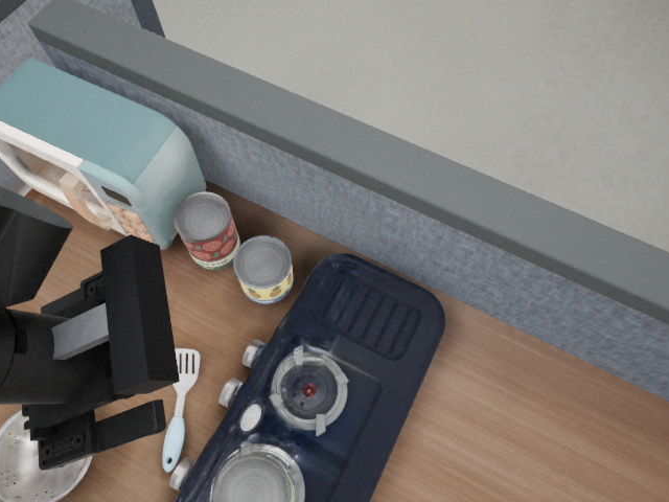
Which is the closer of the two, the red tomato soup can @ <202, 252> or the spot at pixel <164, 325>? The spot at pixel <164, 325>
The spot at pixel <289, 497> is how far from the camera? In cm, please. Around 41.0 cm
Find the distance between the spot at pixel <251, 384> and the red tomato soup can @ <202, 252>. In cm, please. Around 15.7 cm
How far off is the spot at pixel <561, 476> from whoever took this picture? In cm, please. Around 51.7 cm
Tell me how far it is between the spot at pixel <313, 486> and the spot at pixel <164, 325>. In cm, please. Around 25.8 cm
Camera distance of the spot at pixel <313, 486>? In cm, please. Around 47.0 cm
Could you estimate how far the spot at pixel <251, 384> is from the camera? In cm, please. Around 50.5 cm
